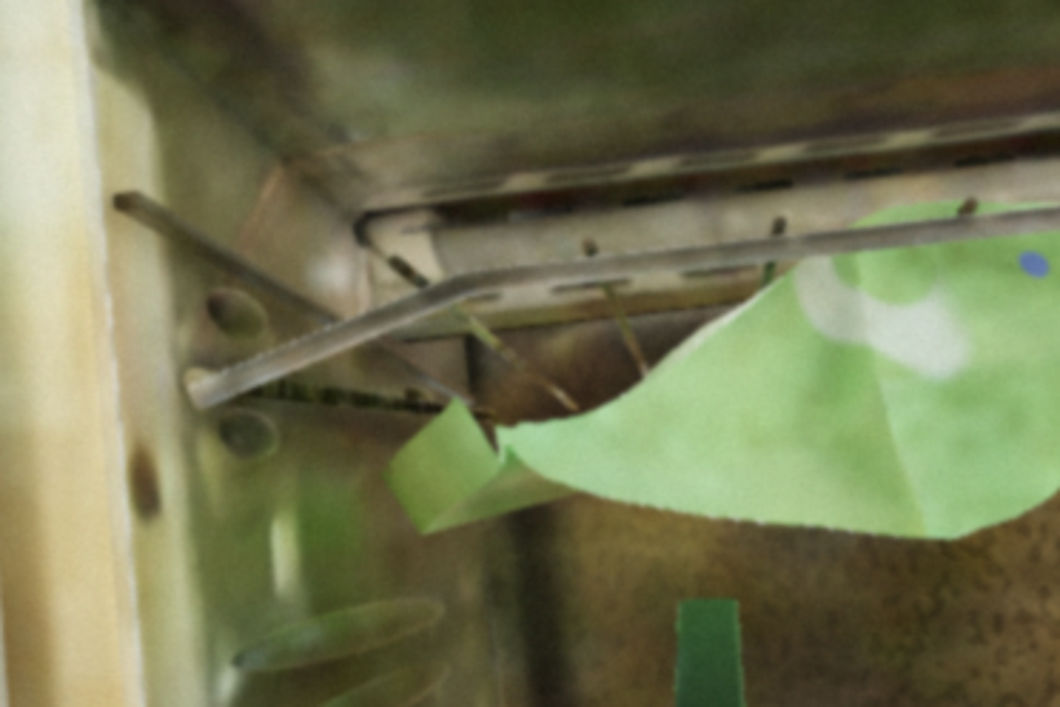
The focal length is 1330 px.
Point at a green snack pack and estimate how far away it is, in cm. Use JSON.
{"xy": [873, 343], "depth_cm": 13.5}
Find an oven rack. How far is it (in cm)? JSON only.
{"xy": [235, 380], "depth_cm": 13.4}
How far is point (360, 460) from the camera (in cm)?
22.0
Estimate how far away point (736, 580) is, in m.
0.337
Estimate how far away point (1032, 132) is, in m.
0.229
